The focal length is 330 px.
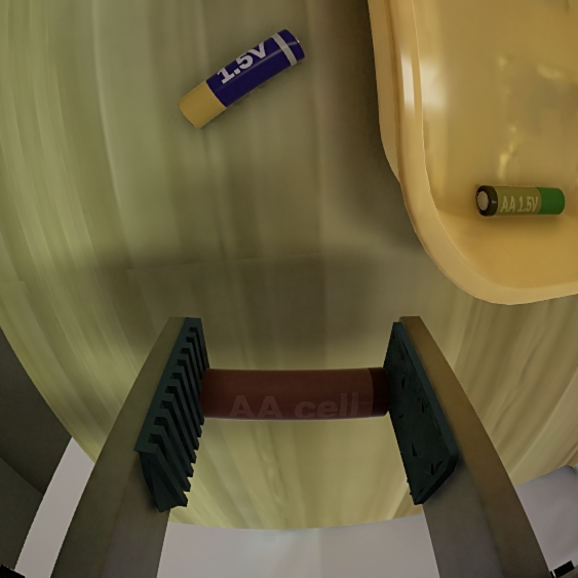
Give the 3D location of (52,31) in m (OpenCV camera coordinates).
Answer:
(-0.109, -0.117, 0.087)

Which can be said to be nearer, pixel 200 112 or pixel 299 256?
pixel 200 112

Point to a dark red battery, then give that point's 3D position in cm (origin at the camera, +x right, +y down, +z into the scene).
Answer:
[265,386], at (-0.6, 2.5, 8.0)

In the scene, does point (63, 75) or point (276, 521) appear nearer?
point (63, 75)

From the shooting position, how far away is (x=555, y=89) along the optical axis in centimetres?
9.9

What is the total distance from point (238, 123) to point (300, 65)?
0.113 ft

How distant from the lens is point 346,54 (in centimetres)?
10.3

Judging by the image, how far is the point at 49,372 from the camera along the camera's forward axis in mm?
192

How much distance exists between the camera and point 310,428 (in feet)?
0.695

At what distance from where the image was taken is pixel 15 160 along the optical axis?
11.8 cm

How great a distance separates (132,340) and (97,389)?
6.7 cm

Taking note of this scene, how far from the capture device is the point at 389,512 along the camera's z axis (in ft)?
1.014

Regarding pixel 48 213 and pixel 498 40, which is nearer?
pixel 498 40

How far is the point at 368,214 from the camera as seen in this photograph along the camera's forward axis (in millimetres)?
137

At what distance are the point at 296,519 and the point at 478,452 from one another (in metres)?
0.355

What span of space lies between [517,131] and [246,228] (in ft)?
0.445

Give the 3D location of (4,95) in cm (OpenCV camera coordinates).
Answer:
(-14.6, -9.6, 9.9)

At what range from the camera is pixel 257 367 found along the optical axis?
181 millimetres
